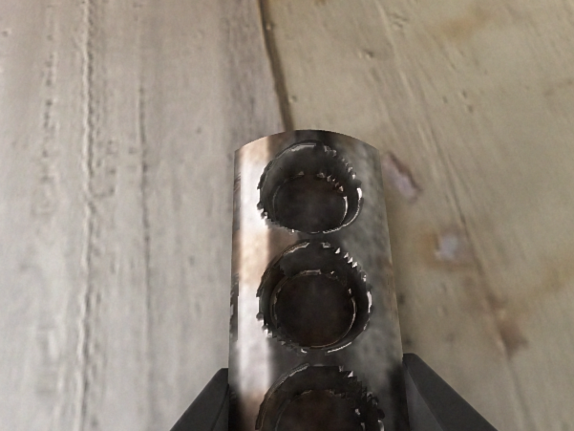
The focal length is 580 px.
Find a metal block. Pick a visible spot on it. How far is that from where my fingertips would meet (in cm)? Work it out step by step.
Where the fingertips would meet: at (317, 384), depth: about 11.4 cm
Metal block: at (327, 392), depth: about 10.3 cm
Ahead = object depth - fingertip depth = 10.3 - 11.4 = -1.1 cm
Right of the fingertips: about 0.2 cm
Down from the fingertips: about -0.2 cm
Distance = sqrt(ahead^2 + right^2 + down^2) = sqrt((-1.1)^2 + 0.2^2 + (-0.2)^2) = 1.1 cm
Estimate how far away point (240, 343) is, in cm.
10.5
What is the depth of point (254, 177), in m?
0.120
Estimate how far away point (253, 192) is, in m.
0.118
